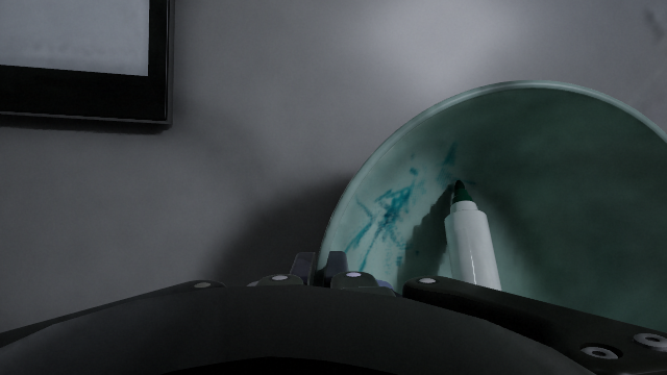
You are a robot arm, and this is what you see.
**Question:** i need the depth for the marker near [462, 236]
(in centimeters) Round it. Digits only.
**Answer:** 18

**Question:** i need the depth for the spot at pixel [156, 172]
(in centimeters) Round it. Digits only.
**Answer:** 21

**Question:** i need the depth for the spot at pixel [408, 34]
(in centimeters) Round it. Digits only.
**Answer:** 24

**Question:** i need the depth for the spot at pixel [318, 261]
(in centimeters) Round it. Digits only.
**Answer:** 14

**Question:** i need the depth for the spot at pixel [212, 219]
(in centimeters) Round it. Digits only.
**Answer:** 22

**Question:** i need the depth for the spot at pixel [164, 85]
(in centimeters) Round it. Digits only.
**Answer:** 20

